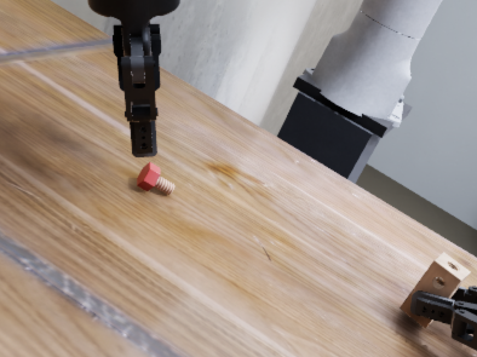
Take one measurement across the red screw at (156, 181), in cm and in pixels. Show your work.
Real span ≈ 3.5 cm
Opposite edges: (140, 172), (172, 191)
Span in pixels = √((172 - 140)² + (191 - 172)²) = 37 px
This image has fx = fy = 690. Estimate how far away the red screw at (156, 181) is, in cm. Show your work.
Distance = focal length × real span / span in pixels = 690 × 3.5 / 37 = 65.3 cm
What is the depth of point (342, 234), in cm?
75.2
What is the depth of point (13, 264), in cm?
49.5
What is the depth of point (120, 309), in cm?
50.2
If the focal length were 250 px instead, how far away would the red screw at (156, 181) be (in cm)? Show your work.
Distance = focal length × real span / span in pixels = 250 × 3.5 / 37 = 23.6 cm
